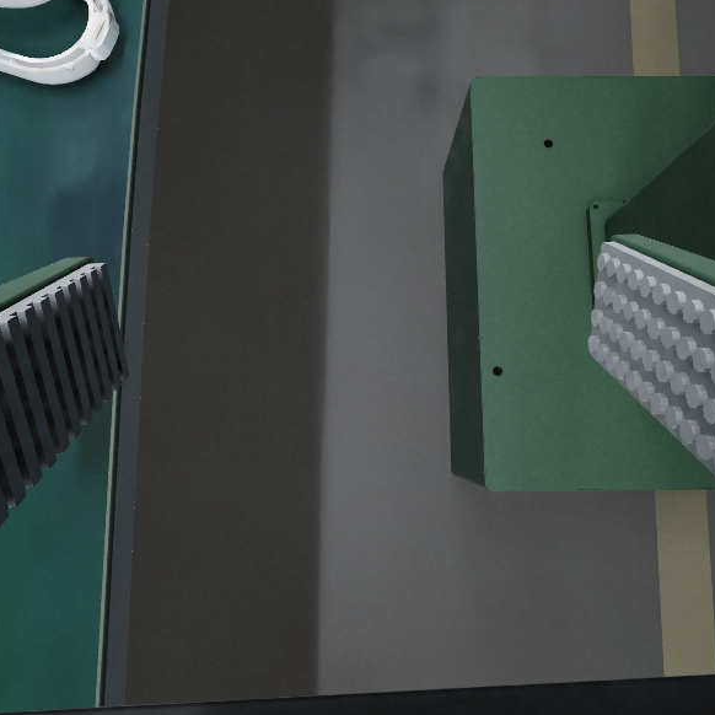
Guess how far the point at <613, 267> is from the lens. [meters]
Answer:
approx. 0.10 m
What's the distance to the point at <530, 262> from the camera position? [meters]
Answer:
approx. 0.73 m
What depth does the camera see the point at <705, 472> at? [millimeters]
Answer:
approx. 694 mm
